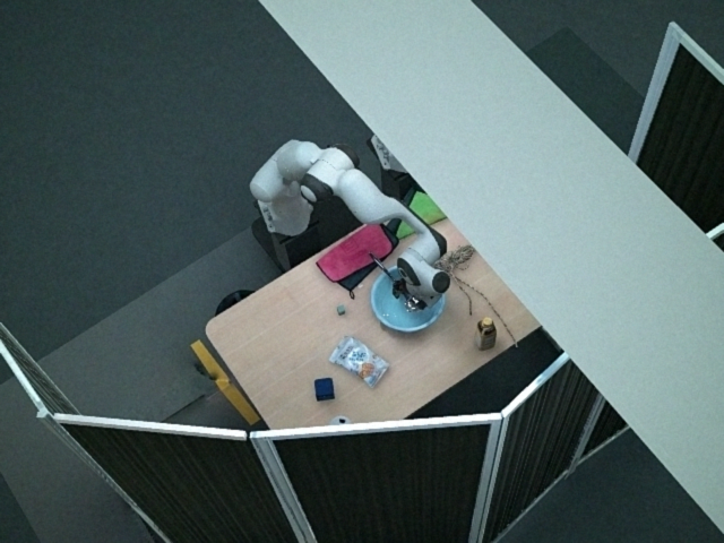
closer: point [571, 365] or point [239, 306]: Point [571, 365].
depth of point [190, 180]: 4.83 meters.
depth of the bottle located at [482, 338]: 3.50 meters.
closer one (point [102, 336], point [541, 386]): Point [541, 386].
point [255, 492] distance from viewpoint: 2.87 meters.
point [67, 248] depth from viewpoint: 4.69 meters.
